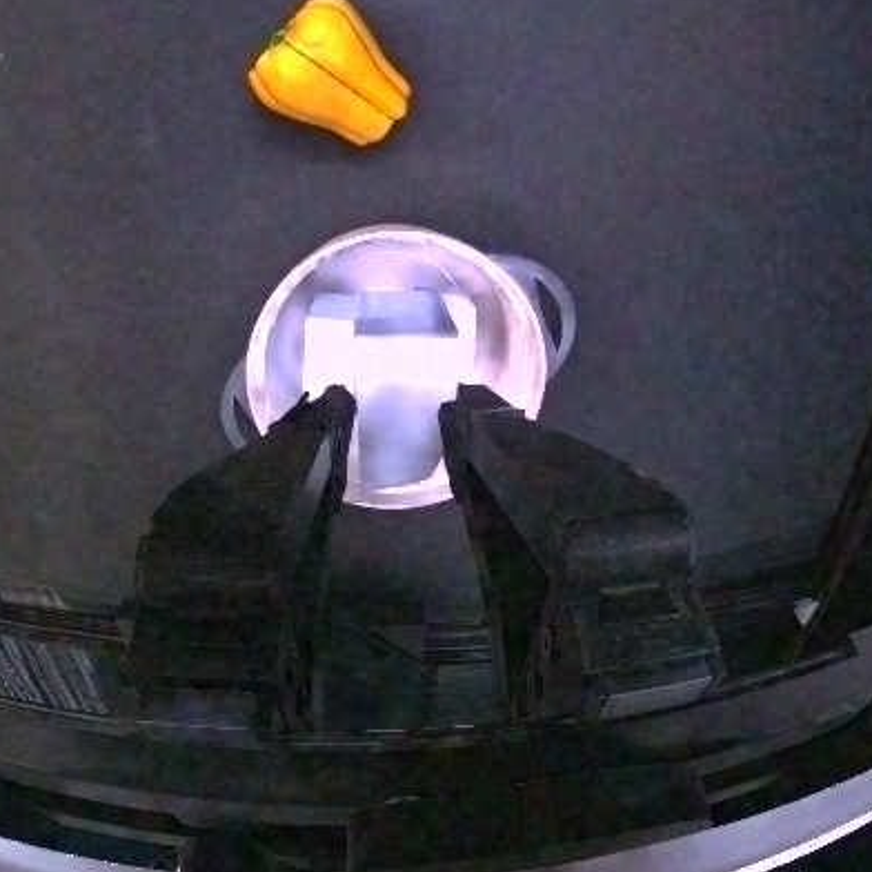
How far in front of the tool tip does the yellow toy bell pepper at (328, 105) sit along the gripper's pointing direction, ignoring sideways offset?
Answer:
105 millimeters
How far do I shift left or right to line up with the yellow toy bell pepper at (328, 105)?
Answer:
left by 19 millimeters
